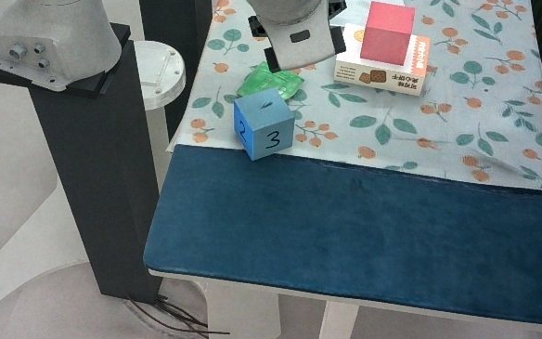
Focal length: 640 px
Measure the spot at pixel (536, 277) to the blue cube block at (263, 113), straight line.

17.1 inches.

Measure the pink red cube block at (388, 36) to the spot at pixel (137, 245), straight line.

28.8 inches.

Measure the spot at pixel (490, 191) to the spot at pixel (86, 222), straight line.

33.2 inches.

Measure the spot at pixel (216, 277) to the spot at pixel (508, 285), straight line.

15.1 inches.

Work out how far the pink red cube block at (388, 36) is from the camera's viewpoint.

39.5 inches.

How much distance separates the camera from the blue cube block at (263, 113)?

36.7 inches.

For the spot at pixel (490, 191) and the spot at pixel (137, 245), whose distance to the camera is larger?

The spot at pixel (137, 245).

